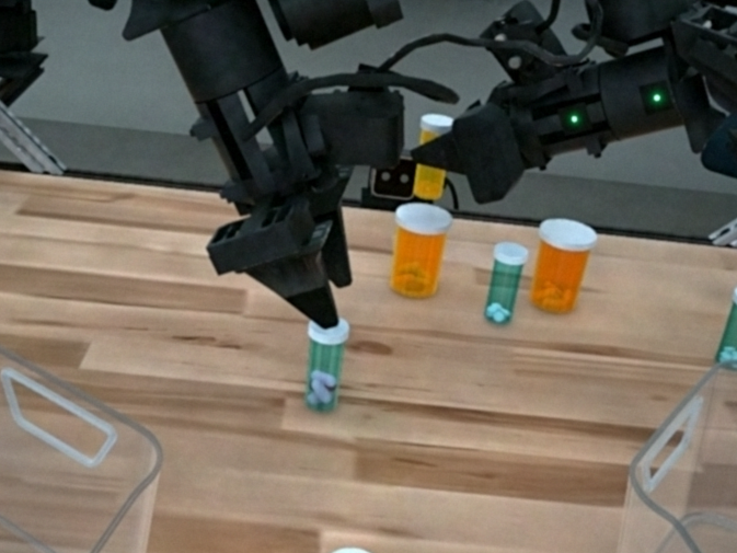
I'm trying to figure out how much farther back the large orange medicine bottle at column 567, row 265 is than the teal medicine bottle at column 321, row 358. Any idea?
155 mm
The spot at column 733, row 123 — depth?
2206 mm
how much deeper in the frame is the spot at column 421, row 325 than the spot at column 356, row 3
242 mm
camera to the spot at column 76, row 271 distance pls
788 mm
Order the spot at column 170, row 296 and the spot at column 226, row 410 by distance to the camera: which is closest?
The spot at column 226, row 410
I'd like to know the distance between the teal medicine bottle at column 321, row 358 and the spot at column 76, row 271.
259 mm
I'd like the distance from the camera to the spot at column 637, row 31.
643 mm
